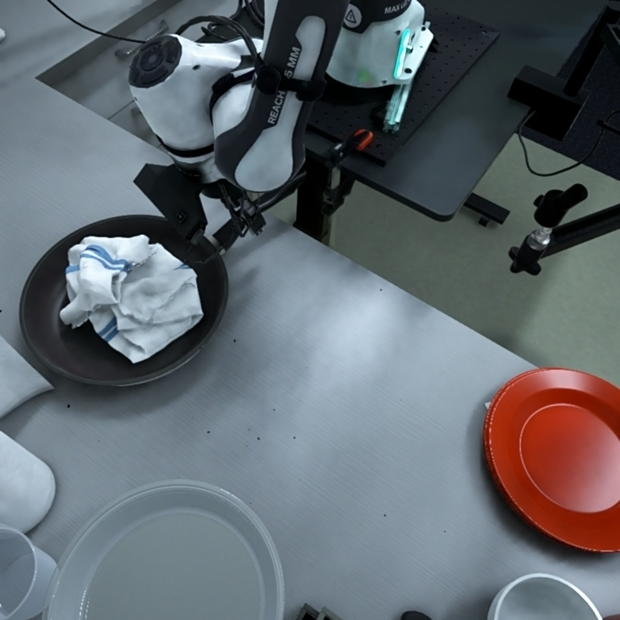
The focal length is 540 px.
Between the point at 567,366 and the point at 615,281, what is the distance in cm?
46.7

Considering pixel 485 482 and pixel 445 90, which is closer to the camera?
pixel 485 482

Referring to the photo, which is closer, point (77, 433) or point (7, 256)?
point (77, 433)

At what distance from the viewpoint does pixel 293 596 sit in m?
0.678

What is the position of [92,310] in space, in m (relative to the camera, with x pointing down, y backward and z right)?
(0.001, -0.791, -0.319)

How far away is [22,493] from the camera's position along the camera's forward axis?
0.639 m

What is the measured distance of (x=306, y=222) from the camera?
3.883 ft

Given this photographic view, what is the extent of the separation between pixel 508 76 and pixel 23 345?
3.193 ft

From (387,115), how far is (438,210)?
0.188 m

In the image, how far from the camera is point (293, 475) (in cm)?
75.5

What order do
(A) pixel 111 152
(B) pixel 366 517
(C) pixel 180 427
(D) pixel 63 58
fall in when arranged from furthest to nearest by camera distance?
(D) pixel 63 58
(A) pixel 111 152
(C) pixel 180 427
(B) pixel 366 517

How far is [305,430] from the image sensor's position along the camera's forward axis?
2.588 feet

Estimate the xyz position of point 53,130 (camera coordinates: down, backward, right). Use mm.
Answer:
(-361, -1084, -515)

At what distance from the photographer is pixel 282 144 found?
562mm

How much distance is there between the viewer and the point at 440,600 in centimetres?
68.3

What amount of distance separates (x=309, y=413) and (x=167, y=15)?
1.188 m

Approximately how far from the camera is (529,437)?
2.568 ft
